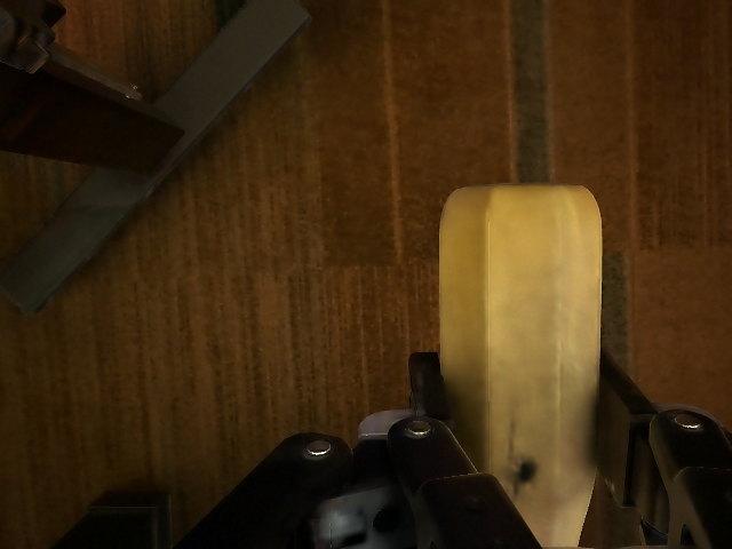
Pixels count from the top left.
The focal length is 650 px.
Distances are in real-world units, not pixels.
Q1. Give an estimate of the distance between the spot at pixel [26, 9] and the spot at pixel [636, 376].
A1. 919 millimeters

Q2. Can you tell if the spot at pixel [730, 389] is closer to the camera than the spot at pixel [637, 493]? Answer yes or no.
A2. No

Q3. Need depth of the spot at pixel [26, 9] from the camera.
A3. 302 millimeters

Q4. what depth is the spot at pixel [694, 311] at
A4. 966 millimeters

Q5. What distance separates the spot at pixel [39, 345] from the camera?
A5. 1001 millimeters

